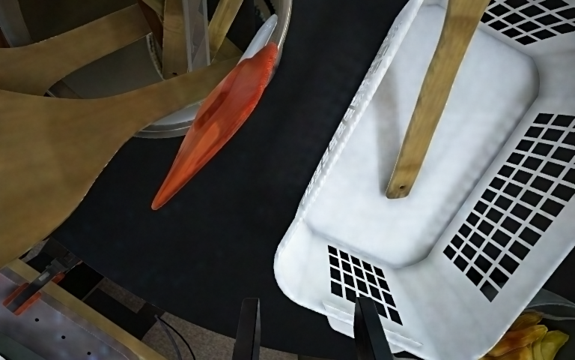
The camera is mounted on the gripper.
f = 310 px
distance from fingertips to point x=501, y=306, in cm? 21.2 centimeters.
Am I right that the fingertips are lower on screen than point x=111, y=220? Yes.
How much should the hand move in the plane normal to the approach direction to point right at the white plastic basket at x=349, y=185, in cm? Right 5.8 centimeters; down 2.9 centimeters.
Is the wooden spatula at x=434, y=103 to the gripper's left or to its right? Right.
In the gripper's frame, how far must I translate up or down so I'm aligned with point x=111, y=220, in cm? Down 7.2 centimeters.
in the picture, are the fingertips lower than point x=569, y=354 No.
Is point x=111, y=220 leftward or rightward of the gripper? Left.
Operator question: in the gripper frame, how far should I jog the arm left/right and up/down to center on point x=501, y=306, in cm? Right 16.8 centimeters; down 8.9 centimeters.
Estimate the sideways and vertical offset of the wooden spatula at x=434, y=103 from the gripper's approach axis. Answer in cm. Right 10.8 centimeters; up 6.7 centimeters.
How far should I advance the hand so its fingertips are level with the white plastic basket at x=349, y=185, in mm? 205 millimeters.
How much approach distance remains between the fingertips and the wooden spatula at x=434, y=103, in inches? 5.8 inches.
